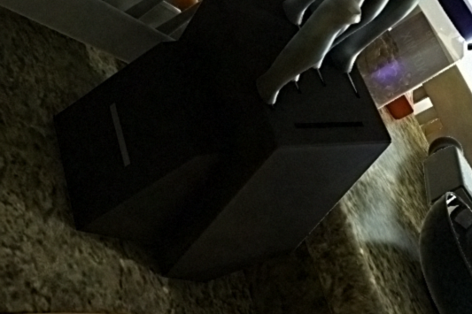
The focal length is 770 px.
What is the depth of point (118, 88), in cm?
55.3
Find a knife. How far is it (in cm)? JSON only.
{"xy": [315, 40], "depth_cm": 43.7}
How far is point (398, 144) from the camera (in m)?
0.99
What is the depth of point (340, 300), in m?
0.63
